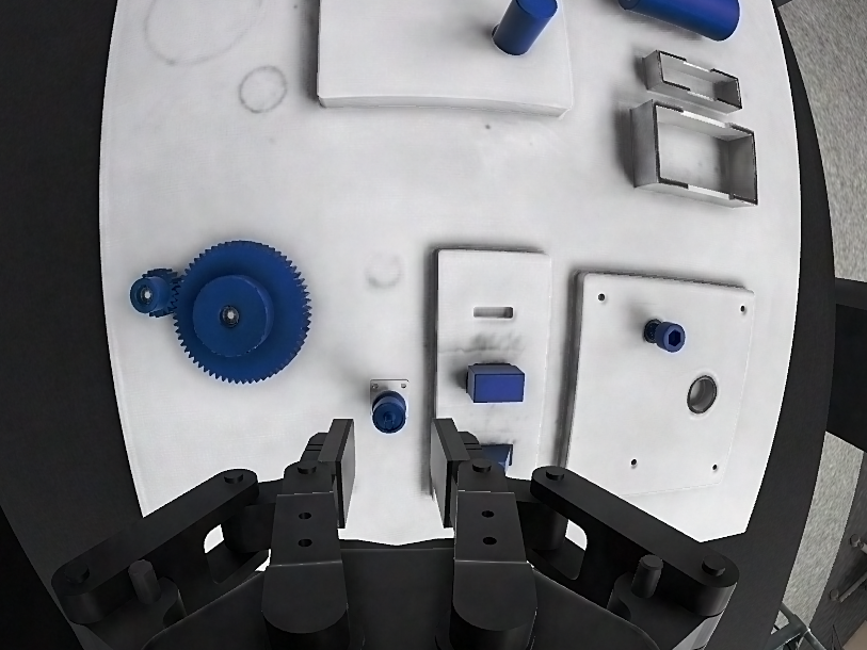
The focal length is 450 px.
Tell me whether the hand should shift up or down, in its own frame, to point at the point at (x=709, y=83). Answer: up
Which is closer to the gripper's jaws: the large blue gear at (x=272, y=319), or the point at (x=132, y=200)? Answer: the large blue gear at (x=272, y=319)
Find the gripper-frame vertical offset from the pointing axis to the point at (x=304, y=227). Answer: 0.078 metres up
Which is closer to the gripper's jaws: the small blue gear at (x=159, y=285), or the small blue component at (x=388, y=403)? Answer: the small blue component
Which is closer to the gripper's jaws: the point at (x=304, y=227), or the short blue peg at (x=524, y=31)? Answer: the point at (x=304, y=227)
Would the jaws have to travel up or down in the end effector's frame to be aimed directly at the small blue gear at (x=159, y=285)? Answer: up
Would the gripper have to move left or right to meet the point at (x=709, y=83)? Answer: right
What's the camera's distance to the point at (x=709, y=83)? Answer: 0.157 metres
